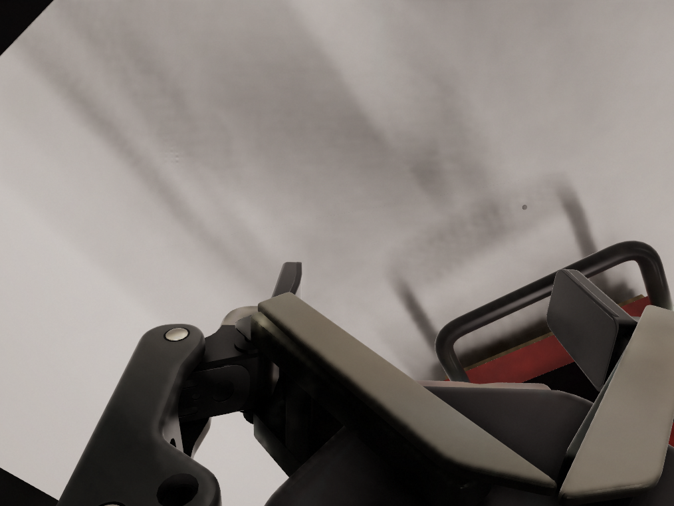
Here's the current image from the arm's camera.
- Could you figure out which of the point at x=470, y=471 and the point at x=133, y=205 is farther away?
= point at x=133, y=205
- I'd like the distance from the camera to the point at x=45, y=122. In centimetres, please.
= 20.0
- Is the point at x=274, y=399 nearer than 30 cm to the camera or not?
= yes
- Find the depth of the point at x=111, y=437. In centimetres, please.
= 7.8
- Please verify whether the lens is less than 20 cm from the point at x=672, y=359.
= yes
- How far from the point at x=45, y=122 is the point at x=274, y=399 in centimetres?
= 16.5
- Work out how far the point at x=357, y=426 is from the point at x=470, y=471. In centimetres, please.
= 2.2
